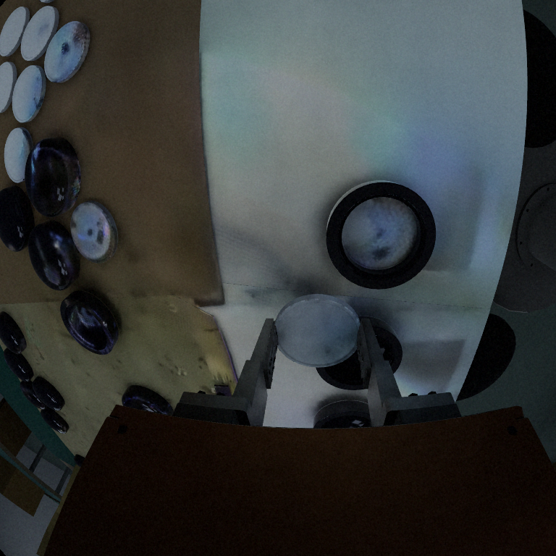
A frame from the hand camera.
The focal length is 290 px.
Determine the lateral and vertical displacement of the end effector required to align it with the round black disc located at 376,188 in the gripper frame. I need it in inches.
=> right 1.2 in / up 3.1 in
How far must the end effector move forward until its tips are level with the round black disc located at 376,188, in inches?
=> 0.7 in
